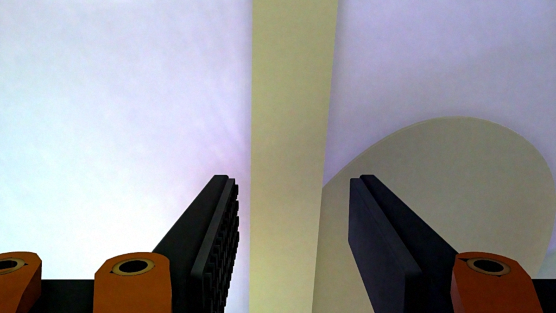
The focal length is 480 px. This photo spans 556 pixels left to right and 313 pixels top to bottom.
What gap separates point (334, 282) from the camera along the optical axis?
18.5 cm

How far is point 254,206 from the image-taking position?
16.8 centimetres

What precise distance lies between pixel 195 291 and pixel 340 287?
11.7 centimetres

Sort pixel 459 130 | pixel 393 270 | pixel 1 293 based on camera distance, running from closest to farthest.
pixel 1 293 < pixel 393 270 < pixel 459 130

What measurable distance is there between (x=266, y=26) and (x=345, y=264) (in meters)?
0.094

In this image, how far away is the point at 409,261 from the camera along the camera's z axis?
0.084 metres

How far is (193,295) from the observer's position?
3.12 inches

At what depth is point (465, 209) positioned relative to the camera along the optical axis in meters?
0.171

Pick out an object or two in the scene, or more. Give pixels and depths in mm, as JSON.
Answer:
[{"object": "cream strip", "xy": [303, 118], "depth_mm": 153}]

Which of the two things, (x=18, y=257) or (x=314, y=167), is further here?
(x=314, y=167)

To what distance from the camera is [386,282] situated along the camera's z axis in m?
0.092

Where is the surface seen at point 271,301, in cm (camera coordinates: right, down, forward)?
(-0.2, 5.7, 18.6)

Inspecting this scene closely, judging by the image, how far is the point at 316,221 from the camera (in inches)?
6.68

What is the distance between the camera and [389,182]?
16.6cm

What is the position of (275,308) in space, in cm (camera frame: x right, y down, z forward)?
(-0.1, 6.0, 18.8)

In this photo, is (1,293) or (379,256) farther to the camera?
(379,256)

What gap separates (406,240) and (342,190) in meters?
0.076

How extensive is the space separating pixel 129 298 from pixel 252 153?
0.102 metres
